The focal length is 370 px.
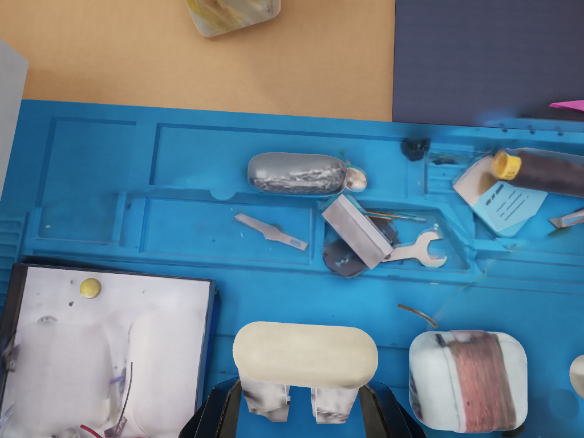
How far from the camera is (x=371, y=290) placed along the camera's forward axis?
0.191m

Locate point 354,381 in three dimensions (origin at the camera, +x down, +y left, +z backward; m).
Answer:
(0.060, -0.023, -0.136)

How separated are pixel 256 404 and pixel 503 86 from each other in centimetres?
21.5

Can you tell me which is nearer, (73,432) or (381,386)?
(381,386)

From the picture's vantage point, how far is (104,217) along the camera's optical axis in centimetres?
20.0

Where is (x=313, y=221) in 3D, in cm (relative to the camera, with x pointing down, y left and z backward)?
(0.1, -1.1, -19.4)

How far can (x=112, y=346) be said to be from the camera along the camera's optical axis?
0.186 m

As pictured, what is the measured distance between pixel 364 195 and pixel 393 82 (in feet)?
0.233

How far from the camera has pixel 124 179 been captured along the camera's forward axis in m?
0.203

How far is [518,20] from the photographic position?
217 mm

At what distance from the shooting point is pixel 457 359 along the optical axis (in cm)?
16.5

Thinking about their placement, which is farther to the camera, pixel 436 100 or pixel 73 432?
pixel 436 100

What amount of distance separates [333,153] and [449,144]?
0.208 feet

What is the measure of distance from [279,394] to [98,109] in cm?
17.9

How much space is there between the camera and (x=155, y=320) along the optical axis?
188 millimetres

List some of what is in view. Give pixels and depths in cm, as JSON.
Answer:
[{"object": "metal block", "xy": [353, 231], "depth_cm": 18.7}, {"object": "shiny grey capsule", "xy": [314, 179], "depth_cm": 18.4}, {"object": "small silver wrench", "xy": [420, 250], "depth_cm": 19.4}, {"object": "cream rounded casing", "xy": [260, 353], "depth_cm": 13.8}, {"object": "earbud charging case", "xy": [453, 364], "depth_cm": 16.4}, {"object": "pink strip", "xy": [578, 108], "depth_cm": 20.5}]

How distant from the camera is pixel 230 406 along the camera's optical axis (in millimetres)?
140

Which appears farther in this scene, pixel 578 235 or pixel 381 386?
pixel 578 235
